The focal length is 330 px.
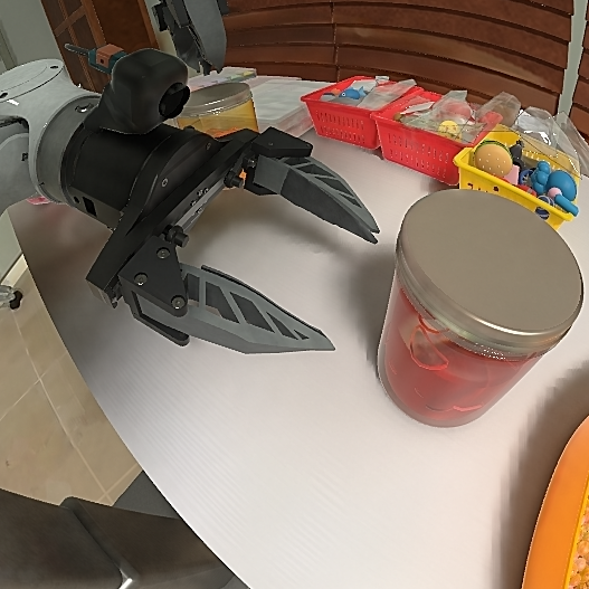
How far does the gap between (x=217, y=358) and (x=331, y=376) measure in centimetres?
7.6

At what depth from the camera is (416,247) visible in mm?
117

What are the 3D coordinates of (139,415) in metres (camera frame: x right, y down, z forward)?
(-0.100, 0.078, 0.188)

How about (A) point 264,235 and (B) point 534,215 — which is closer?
(B) point 534,215

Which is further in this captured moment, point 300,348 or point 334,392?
point 334,392

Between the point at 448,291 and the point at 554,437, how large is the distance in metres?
0.151

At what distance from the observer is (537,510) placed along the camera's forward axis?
0.412ft

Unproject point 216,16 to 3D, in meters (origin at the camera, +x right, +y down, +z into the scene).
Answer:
(-0.052, -0.212, 0.185)

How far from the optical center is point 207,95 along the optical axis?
285 millimetres

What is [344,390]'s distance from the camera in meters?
0.191

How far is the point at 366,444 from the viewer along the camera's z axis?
168 mm

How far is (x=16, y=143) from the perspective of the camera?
0.465ft

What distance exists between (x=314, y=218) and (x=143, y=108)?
0.198 metres

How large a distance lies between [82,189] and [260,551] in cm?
21.4

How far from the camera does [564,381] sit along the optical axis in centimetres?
17.2

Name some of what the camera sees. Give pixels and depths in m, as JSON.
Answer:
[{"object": "red basket", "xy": [314, 96], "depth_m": 0.385}, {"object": "container", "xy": [502, 114], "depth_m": 0.274}]

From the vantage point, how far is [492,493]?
13.9 cm

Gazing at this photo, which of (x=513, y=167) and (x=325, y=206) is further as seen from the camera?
(x=513, y=167)
